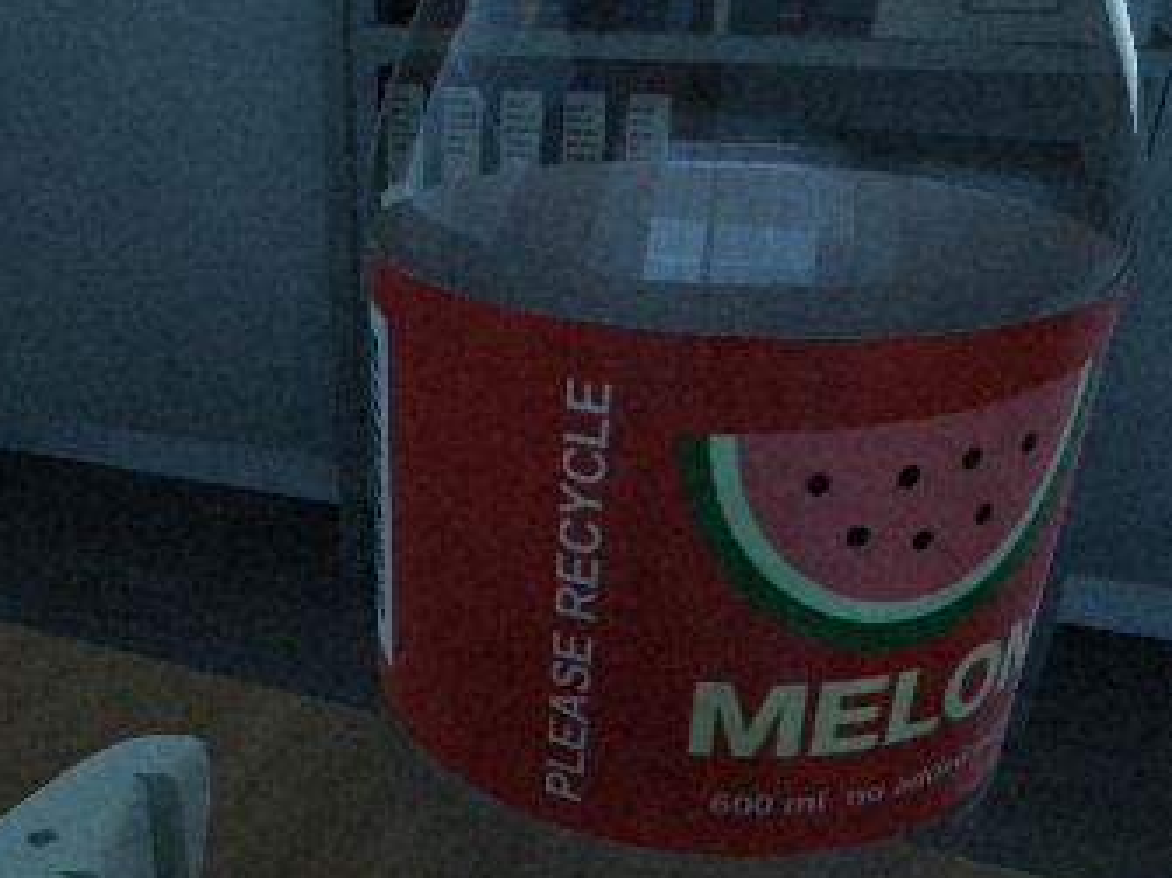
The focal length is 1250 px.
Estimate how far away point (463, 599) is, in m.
0.105
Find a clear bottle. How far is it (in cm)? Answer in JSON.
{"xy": [876, 15], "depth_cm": 7.8}
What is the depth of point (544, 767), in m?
0.107
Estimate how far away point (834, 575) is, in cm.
9.2
